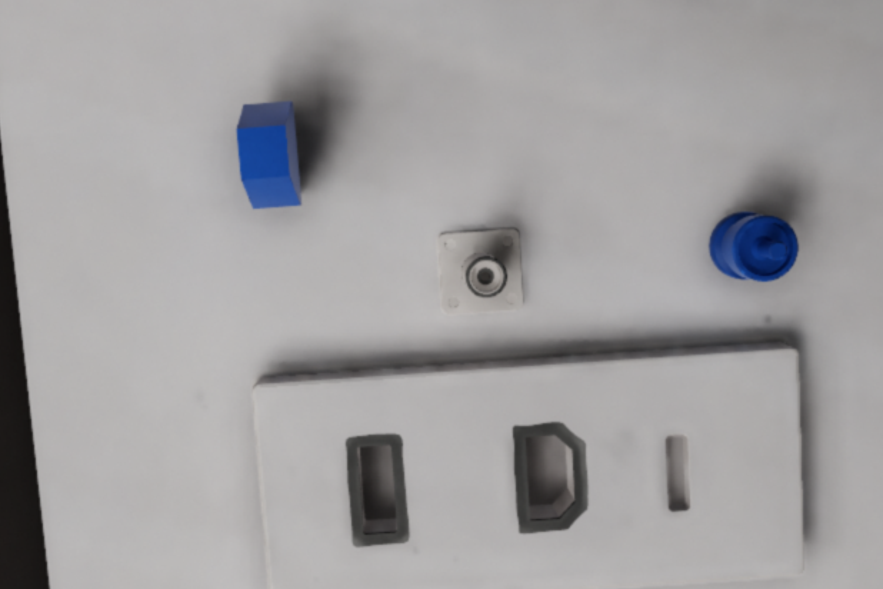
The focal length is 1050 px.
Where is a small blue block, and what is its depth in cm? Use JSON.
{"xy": [272, 120], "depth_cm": 20.2}
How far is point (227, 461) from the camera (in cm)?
23.3
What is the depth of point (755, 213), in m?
0.223
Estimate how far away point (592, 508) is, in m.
0.226
